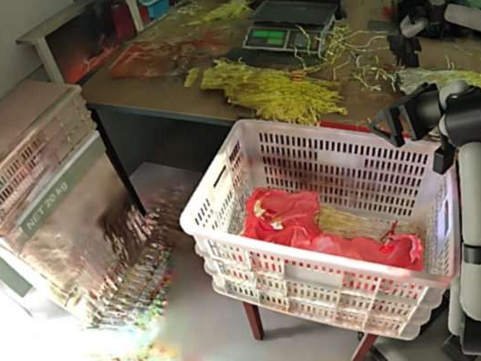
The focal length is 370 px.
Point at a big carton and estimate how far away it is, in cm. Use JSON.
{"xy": [91, 213], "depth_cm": 143.8}
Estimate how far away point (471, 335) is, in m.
0.392
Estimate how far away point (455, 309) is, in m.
0.416
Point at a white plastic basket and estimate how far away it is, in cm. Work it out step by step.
Pixel: (427, 218)
Edges: (308, 319), (338, 129)
Size in the image = √((338 − 308)² + (319 − 129)²) = 192 px
Physical size ≈ 52.4 cm
Distance = focal length × physical size / size in the image = 370 × 52.4 / 192 = 101.0 cm
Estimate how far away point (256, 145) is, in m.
1.094
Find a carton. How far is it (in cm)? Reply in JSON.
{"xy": [23, 228], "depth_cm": 110.2}
